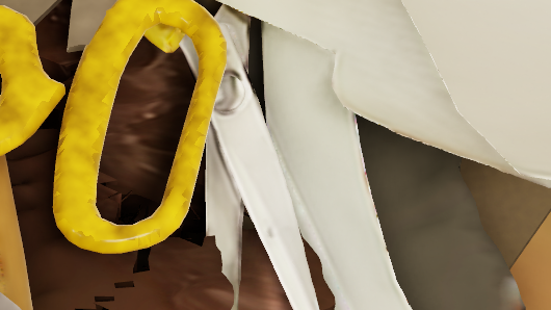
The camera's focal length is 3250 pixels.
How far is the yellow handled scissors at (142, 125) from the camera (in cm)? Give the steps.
Real size ≈ 4.6 cm
Edge pixels: (62, 118), (207, 132)
Apparent size = √((207 − 62)² + (132 − 118)²) = 146 px
Depth = focal length × real size / apparent size = 3250 × 4.6 / 146 = 102.4 cm
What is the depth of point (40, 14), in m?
1.045
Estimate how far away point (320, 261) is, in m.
1.050
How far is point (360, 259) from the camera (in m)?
1.053
